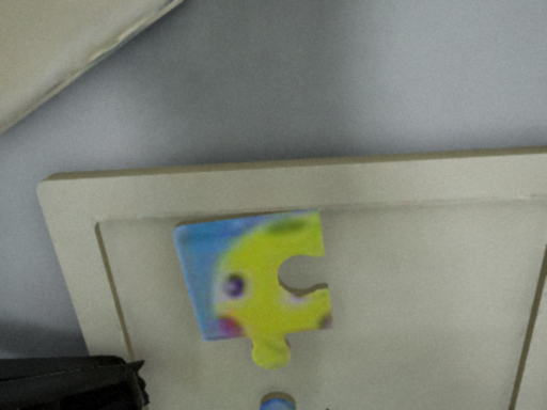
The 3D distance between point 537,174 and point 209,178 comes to 6 cm.
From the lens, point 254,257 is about 9 cm away.
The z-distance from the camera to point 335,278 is 9 cm.
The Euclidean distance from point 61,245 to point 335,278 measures 6 cm.
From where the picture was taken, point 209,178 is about 8 cm away.
